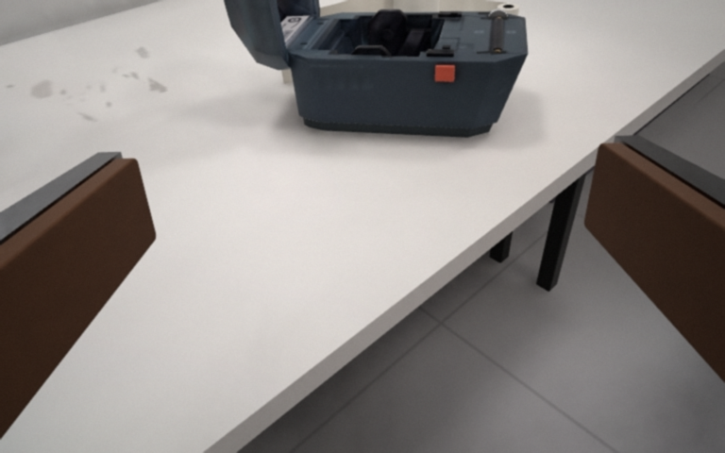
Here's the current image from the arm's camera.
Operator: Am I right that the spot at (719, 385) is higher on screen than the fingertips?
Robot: no
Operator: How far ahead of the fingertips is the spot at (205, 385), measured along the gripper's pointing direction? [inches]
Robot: 6.2 in
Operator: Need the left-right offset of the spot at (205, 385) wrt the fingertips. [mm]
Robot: left 101 mm
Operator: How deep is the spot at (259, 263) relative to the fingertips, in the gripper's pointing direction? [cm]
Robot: 26.4 cm
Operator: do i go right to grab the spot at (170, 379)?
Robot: no
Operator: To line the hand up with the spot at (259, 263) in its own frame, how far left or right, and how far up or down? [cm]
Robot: left 8.3 cm / down 17.5 cm
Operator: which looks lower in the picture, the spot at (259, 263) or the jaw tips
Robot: the spot at (259, 263)
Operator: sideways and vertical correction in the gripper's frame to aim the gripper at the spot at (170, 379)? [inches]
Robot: left 4.9 in / down 8.0 in
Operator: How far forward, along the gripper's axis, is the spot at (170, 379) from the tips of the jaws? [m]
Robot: 0.164 m
